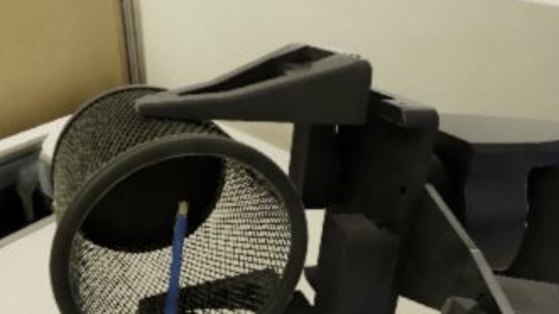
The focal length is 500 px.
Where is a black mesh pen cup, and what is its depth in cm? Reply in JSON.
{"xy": [152, 157], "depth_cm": 14.5}
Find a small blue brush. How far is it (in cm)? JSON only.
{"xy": [174, 286], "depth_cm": 20.6}
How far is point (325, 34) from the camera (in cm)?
47.4
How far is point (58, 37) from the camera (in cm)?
63.2
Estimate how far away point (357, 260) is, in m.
0.187
